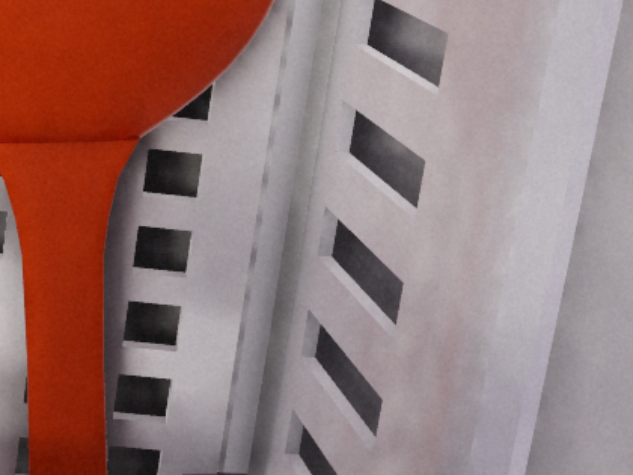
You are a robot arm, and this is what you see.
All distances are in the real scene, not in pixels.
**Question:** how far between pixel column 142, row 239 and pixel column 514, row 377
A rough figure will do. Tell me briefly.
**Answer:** Approximately 2 inches.

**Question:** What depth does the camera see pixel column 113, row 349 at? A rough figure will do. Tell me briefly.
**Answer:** Close to 6 inches.

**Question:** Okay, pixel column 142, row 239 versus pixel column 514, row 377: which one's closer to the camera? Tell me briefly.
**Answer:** Pixel column 514, row 377 sits closer.

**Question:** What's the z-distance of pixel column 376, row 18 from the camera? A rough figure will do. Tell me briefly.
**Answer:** Somewhere near 6 inches.

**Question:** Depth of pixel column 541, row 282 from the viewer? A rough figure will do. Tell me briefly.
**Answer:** 5 inches, roughly.

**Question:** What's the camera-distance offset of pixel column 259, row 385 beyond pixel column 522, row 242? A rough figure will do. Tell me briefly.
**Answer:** It's 2 inches farther away.

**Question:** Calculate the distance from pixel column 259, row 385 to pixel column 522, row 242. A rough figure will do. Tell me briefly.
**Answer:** I get 2 inches.

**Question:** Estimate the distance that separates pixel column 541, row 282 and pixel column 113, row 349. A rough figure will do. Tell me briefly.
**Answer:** That's roughly 2 inches.

